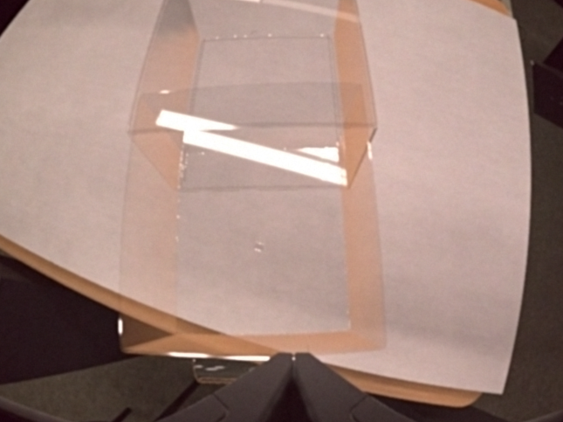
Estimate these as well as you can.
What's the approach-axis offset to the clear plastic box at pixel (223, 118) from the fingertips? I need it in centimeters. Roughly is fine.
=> ~12 cm.
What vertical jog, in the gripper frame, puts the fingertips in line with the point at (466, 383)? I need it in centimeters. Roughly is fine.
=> Down 11 cm.
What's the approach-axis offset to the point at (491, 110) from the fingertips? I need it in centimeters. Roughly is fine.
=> ~26 cm.
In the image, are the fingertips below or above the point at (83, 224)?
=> Below.
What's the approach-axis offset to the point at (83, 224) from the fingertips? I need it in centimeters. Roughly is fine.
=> ~20 cm.
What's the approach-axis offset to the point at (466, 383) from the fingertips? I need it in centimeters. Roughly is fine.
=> ~17 cm.
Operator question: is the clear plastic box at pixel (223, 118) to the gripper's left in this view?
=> Yep.
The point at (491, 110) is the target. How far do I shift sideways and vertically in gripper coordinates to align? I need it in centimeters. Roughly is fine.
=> Right 22 cm / up 15 cm.
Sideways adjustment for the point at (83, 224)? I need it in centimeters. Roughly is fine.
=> Left 21 cm.
